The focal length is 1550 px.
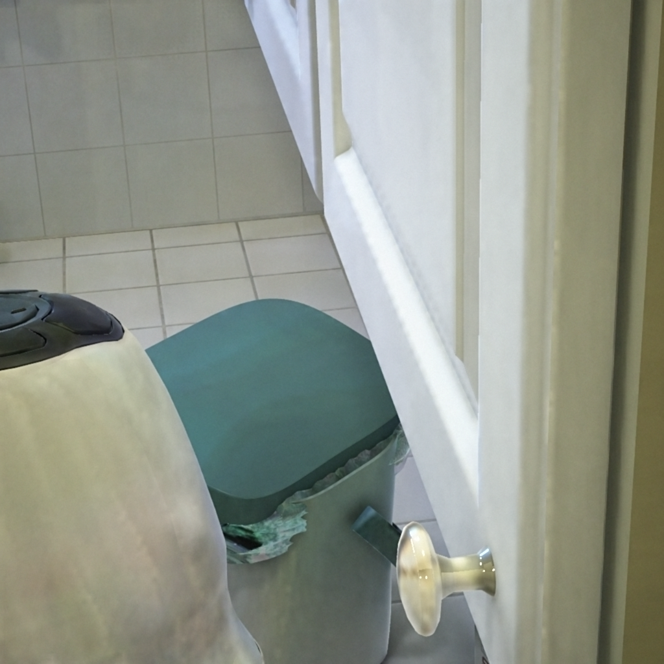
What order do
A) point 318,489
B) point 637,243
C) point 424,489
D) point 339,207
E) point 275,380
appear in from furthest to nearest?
point 424,489 → point 275,380 → point 318,489 → point 339,207 → point 637,243

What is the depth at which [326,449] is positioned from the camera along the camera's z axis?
106.4 cm

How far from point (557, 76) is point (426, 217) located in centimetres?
14.6

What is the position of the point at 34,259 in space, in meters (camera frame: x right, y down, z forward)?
(-0.372, -0.091, 1.941)

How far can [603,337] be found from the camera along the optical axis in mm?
355

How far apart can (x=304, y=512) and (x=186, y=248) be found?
94.7 cm

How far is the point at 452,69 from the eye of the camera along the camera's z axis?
41.2 cm

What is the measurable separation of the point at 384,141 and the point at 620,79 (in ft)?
0.71

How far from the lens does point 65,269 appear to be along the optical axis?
1.91m

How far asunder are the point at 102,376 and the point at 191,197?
5.316 ft

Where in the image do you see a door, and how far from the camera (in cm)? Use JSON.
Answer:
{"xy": [513, 230], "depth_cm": 36.1}

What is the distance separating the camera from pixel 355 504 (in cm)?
107.7

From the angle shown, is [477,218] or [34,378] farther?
[477,218]

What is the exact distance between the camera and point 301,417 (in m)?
1.09

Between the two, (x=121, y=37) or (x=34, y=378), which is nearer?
(x=34, y=378)

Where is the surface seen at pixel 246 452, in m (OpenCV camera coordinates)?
(-0.059, 0.084, 1.072)

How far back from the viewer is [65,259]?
6.351ft

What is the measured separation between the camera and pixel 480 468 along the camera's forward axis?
16.78 inches
